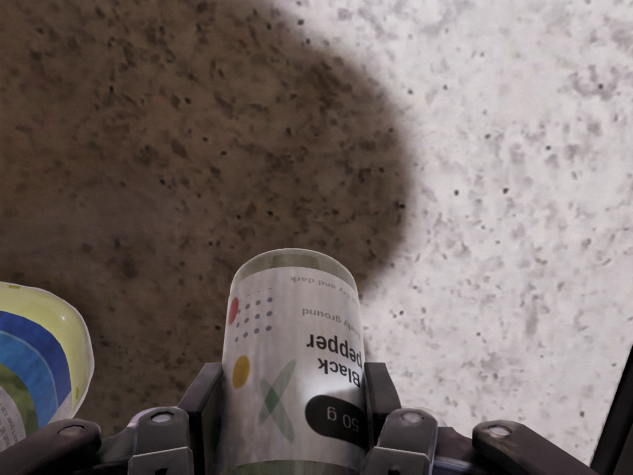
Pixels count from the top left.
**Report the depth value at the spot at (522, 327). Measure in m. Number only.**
0.268

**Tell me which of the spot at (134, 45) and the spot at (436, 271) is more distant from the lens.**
spot at (436, 271)

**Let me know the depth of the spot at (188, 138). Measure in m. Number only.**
0.236

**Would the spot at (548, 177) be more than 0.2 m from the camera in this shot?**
Yes.

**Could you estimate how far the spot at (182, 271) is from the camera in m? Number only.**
0.260

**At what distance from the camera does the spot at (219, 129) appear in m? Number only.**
0.235

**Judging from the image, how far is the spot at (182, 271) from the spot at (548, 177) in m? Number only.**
0.180

